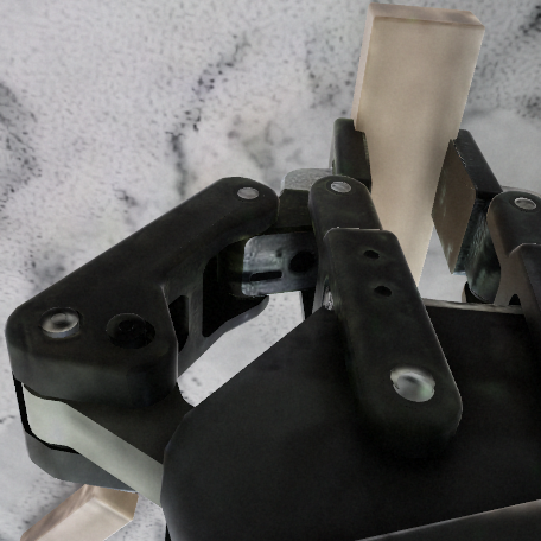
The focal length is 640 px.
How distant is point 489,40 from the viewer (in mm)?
202

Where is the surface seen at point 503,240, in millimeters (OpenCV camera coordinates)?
(42, -6, 115)

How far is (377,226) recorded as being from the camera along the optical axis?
0.375ft

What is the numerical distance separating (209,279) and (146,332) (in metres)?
0.045

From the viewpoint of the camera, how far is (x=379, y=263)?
9.7 cm

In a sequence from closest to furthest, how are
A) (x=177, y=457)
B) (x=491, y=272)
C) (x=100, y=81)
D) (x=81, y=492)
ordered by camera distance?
(x=177, y=457)
(x=491, y=272)
(x=100, y=81)
(x=81, y=492)

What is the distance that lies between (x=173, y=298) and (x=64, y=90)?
0.142 metres

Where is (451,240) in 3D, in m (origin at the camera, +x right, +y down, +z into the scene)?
(0.042, -0.007, 0.148)

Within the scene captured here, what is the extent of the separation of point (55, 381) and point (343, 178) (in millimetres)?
70

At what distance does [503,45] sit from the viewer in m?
0.203

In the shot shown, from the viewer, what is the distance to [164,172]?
232mm

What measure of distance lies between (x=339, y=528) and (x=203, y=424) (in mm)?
20

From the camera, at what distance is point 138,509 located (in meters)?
0.344

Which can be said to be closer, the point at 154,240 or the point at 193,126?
the point at 154,240

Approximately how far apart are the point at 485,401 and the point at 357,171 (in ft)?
0.216

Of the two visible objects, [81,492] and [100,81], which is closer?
[100,81]

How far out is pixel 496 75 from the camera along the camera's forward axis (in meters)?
0.208

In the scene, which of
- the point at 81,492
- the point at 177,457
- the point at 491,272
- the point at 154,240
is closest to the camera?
the point at 177,457

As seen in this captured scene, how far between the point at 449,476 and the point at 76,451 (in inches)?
2.04

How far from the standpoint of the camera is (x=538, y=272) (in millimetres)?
99

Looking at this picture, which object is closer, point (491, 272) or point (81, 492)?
point (491, 272)

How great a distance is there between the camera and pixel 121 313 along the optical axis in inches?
3.52

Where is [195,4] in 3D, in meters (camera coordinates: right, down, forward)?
(-0.024, -0.085, 0.198)
